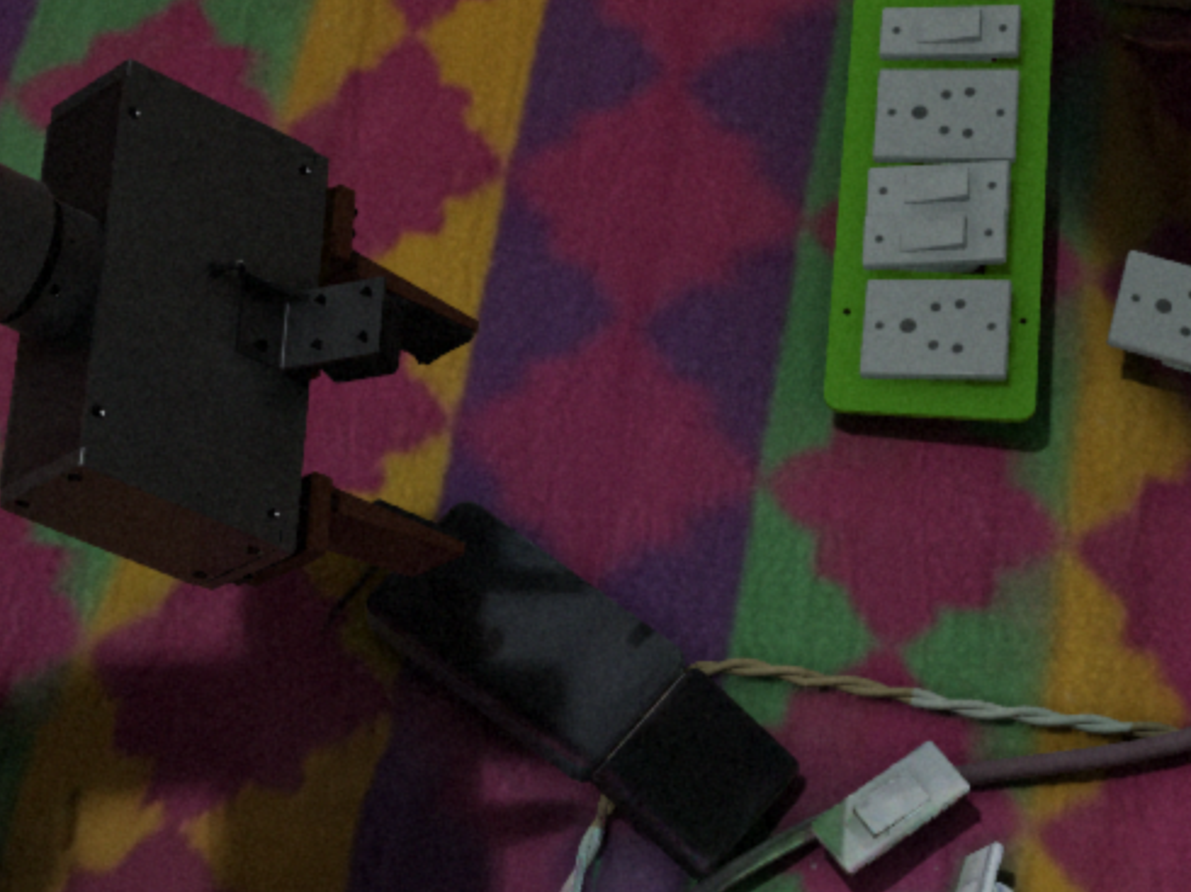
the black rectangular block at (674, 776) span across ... 0.05 m
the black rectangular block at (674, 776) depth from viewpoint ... 1.29 m
